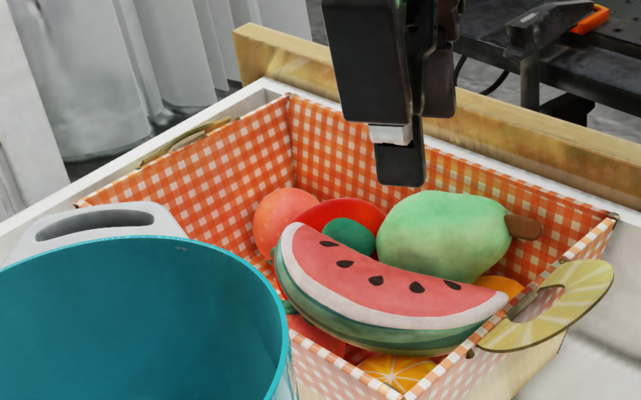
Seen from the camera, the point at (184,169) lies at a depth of 62.4 cm.
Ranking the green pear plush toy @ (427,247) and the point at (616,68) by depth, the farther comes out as the point at (616,68).
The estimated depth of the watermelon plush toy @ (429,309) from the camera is 50.1 cm.
